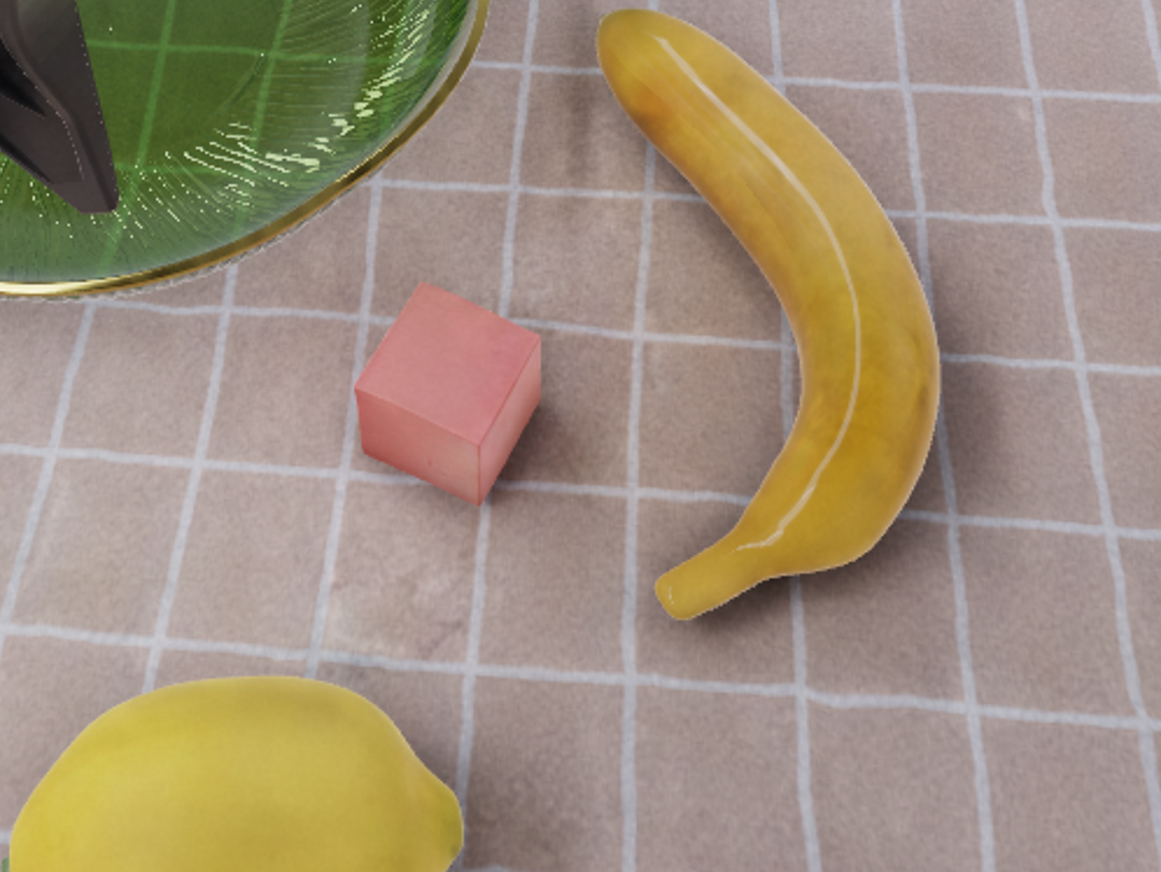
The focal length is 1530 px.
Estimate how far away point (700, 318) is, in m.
0.419
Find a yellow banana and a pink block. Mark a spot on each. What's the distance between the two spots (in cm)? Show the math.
Yellow banana: at (863, 285), depth ≈ 37.9 cm
Pink block: at (467, 416), depth ≈ 36.5 cm
Difference across the image ≈ 10.3 cm
Depth difference = 37.9 - 36.5 = 1.4 cm
Straight-line distance = sqrt(difference across the image^2 + depth difference^2) = sqrt(10.3^2 + 1.4^2) = 10.4 cm
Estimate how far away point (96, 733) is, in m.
0.307
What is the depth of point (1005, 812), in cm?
34.3
